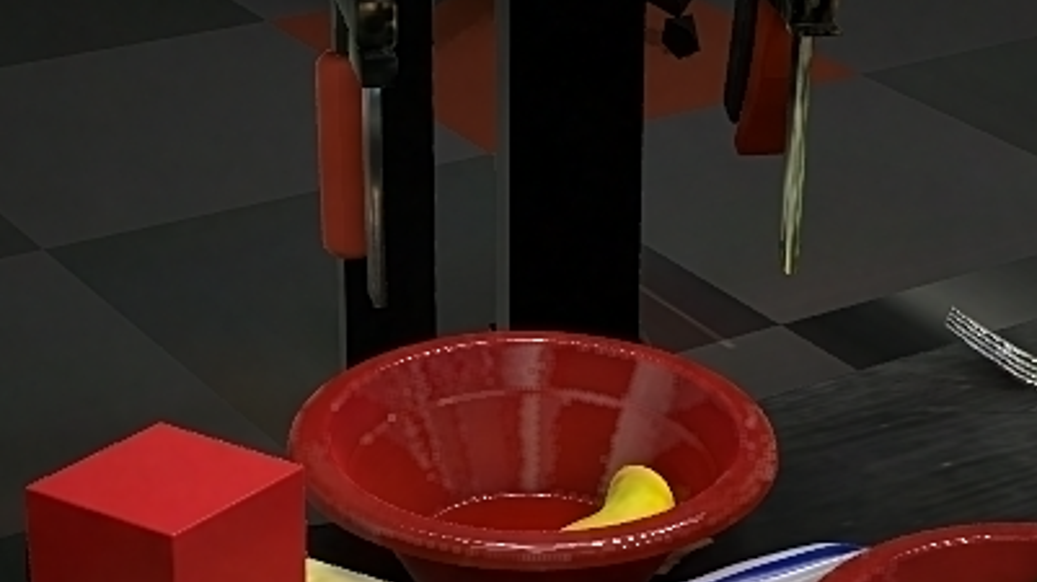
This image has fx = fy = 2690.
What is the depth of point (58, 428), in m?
2.636
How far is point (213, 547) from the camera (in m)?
0.630
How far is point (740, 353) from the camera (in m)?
2.850
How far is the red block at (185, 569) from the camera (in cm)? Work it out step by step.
Real size: about 6.5 cm
Edge pixels: (31, 573), (305, 566)
Apparent size = sqrt((305 - 31)^2 + (573 - 566)^2) = 274 px
Distance from the camera = focal length * real size / apparent size = 2690 * 6.5 / 274 = 63.8 cm
